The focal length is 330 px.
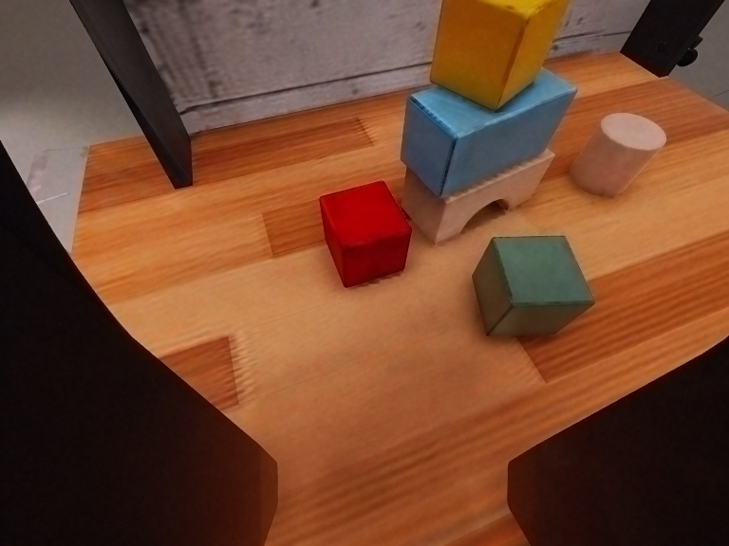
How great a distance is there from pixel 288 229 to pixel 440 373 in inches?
3.82

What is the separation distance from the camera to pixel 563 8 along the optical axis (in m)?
0.105

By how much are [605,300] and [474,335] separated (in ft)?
0.203

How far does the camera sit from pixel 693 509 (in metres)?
0.039

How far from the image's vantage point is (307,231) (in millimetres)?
163

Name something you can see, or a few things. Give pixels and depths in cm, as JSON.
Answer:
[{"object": "red block", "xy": [377, 240], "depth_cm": 12.5}, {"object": "green block", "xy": [511, 291], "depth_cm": 11.3}, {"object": "wooden arch block", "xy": [509, 190], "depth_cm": 15.3}, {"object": "cylinder", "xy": [625, 148], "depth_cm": 15.3}, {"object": "blue block", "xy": [467, 147], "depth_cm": 11.7}]

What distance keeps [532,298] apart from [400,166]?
110 millimetres

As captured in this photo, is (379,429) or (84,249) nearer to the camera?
(379,429)

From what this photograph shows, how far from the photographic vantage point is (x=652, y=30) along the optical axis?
9.31 inches

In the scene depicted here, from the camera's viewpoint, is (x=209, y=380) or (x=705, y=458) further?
(x=209, y=380)

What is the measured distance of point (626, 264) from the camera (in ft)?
0.505

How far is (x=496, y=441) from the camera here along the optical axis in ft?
0.376

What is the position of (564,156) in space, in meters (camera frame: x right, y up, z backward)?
(0.116, 0.068, -0.194)

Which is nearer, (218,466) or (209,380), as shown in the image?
(218,466)

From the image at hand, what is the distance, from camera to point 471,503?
105 mm

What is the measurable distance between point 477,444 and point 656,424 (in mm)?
80

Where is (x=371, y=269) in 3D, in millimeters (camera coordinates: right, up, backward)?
(3, 1, -140)

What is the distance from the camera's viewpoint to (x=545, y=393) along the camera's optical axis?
0.404 feet
